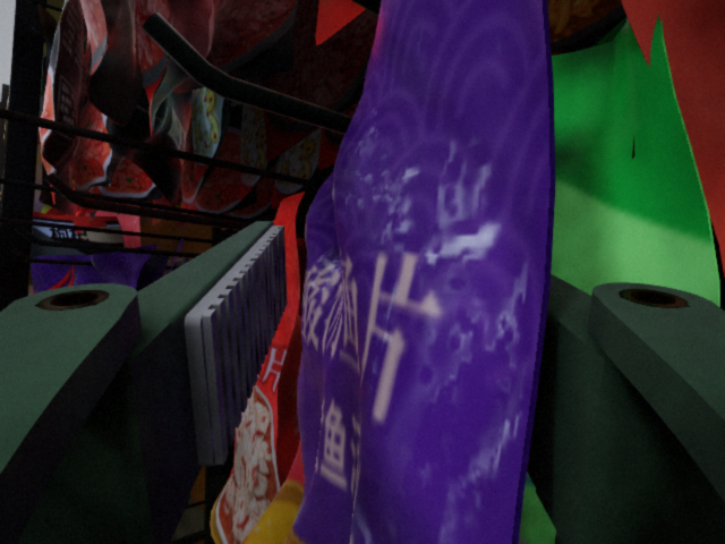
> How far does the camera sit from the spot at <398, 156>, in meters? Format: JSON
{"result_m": 0.095}
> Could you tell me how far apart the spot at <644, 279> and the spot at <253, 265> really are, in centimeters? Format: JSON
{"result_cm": 8.0}
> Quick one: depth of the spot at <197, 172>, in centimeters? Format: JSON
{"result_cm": 44.1}
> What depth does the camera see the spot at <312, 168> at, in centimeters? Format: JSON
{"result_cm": 42.0}
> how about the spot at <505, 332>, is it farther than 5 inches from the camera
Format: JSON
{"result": false}
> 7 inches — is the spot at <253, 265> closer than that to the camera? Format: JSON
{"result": true}
